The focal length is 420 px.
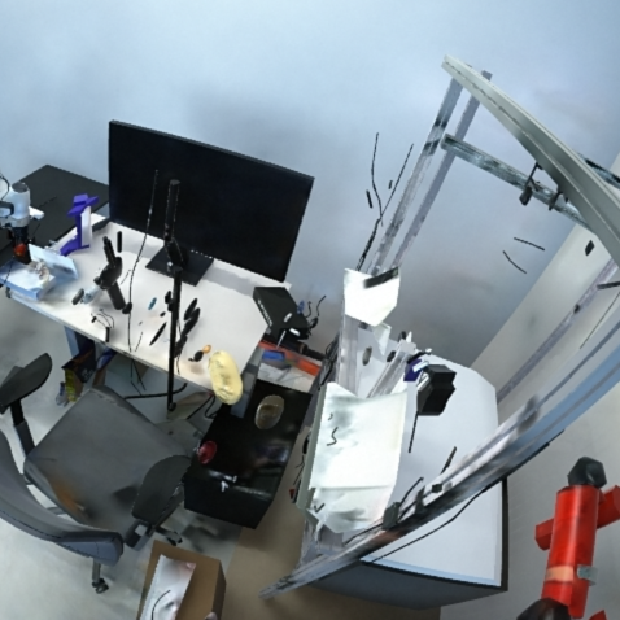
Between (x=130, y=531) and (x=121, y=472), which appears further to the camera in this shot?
(x=121, y=472)

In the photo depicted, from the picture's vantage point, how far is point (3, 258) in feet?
4.778

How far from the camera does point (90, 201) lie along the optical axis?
135.1cm

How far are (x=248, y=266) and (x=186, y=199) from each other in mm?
318

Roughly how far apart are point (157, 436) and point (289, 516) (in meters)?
0.793

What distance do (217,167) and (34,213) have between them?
0.880 m

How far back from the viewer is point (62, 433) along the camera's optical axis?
49.64 inches

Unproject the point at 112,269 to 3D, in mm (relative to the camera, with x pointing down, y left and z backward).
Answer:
(-125, 608, -1182)

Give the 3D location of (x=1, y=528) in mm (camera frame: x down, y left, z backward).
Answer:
(973, 1334, -1300)

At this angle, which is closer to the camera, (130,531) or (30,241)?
(130,531)

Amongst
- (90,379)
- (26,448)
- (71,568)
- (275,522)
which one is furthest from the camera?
(90,379)

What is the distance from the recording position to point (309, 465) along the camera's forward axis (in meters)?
0.893

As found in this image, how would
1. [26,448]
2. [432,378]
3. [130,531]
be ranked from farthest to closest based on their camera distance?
[26,448] → [130,531] → [432,378]

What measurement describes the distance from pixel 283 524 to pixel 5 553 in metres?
1.280

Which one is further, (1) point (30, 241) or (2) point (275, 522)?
(2) point (275, 522)

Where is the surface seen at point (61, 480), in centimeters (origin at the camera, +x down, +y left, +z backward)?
(57.9, 82.5, -114.6)

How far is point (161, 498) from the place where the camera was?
1.001 metres

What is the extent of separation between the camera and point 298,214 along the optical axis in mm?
1255

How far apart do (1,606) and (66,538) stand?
111.4cm

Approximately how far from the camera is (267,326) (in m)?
1.459

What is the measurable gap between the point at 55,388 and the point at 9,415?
29.3cm

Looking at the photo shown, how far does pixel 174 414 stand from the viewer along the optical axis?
1.985 metres

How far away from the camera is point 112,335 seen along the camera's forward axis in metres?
1.244
